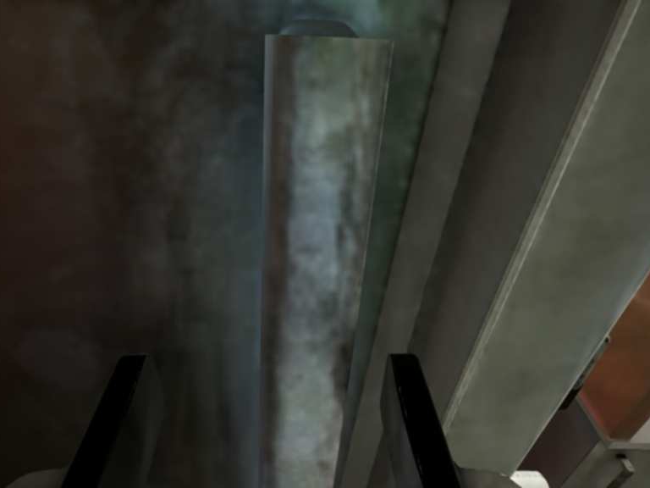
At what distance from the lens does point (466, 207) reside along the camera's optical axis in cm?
15.7

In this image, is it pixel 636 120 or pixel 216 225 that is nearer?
pixel 636 120

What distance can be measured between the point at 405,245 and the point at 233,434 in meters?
0.10

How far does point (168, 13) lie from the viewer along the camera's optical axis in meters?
0.08

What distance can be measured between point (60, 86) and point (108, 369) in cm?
9.7

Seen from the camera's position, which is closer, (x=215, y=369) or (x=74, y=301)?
(x=74, y=301)

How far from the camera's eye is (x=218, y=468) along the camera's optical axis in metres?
0.18

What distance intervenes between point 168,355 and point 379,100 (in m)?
0.11

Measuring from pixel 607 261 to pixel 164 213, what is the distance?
11.3 cm

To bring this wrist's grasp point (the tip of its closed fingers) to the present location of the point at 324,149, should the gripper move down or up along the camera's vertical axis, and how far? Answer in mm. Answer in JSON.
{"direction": "up", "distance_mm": 46}

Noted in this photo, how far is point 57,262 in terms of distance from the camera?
11.5 centimetres

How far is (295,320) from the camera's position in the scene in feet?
0.27

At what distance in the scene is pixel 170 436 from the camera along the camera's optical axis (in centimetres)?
16.7

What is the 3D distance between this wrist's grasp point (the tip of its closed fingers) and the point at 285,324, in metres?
0.03

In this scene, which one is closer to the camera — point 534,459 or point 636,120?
point 636,120

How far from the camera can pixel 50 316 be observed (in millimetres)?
127

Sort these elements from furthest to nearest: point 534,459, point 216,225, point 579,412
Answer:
point 534,459 > point 579,412 > point 216,225

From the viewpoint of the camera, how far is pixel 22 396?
148 mm

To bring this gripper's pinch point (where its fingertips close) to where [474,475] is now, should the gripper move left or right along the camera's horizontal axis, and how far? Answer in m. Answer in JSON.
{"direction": "right", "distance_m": 0.040}

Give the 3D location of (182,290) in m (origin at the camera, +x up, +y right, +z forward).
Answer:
(-0.014, -0.043, 0.124)

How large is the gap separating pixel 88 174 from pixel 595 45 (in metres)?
0.11

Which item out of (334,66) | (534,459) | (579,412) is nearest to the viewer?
(334,66)

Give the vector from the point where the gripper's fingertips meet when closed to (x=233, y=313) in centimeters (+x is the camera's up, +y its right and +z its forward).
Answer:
(0.9, -1.5, 2.4)

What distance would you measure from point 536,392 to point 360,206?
0.10 m

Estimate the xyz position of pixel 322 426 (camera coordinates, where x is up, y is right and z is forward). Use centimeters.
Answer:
(-4.1, -0.1, 9.5)

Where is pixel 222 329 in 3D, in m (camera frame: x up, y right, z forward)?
(-0.028, -0.034, 0.134)

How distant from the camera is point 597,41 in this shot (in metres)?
0.08
